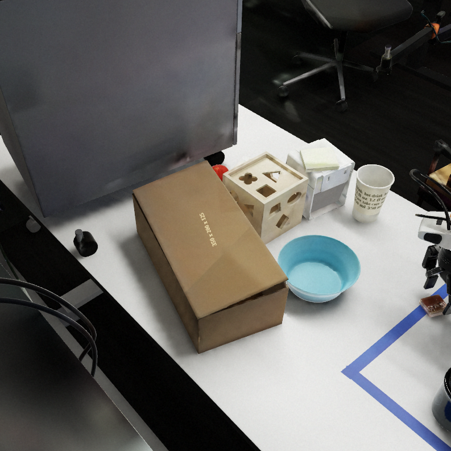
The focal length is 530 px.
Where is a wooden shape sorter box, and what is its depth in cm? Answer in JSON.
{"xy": [269, 216], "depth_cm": 123.2}
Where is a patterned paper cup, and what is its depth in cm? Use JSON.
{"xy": [373, 191], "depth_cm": 123.5}
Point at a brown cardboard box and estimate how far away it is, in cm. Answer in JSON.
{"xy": [182, 210], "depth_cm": 118.3}
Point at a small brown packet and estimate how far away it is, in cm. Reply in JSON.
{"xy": [436, 302], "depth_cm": 113.3}
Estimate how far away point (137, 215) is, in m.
1.274
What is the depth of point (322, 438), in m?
0.968
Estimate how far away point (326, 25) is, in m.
2.610
